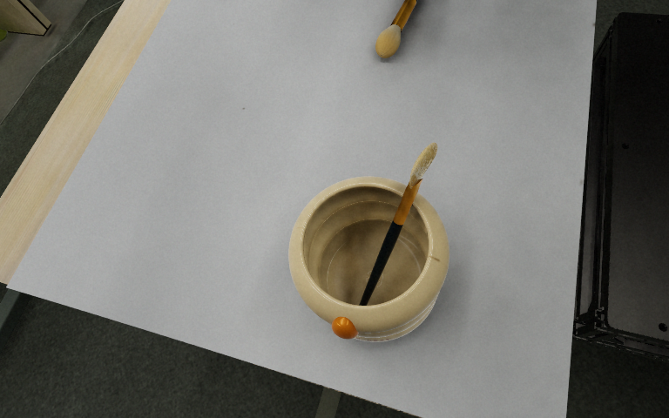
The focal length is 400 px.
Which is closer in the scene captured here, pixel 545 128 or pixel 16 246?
pixel 545 128

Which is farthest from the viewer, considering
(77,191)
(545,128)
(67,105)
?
(67,105)

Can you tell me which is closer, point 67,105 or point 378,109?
point 378,109

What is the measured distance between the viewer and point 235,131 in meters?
0.430

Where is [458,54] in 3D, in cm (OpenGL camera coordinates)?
(13.0, 16.2, -42.4)

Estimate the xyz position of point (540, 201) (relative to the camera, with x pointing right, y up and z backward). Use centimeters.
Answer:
(17.7, 0.6, -34.8)

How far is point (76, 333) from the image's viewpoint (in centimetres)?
105.3

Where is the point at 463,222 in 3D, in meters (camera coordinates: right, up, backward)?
(0.112, -0.012, -0.351)

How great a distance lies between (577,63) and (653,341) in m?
0.371

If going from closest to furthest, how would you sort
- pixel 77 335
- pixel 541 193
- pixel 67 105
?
pixel 541 193 → pixel 67 105 → pixel 77 335

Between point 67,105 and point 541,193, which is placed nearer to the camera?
point 541,193

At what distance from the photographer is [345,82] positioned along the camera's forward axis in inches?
17.05

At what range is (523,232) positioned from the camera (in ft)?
1.114

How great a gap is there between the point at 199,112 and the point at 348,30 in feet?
0.633

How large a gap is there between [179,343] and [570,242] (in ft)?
3.061

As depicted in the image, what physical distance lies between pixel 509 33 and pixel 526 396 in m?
0.349

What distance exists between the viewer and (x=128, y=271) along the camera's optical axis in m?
0.384

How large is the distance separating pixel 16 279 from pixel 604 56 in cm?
92.2

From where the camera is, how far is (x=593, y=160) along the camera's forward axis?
686 mm

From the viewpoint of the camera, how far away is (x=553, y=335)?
305 millimetres

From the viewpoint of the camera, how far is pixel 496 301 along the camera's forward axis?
32.1cm

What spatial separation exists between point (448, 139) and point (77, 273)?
0.381m

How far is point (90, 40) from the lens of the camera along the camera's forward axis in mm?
1511
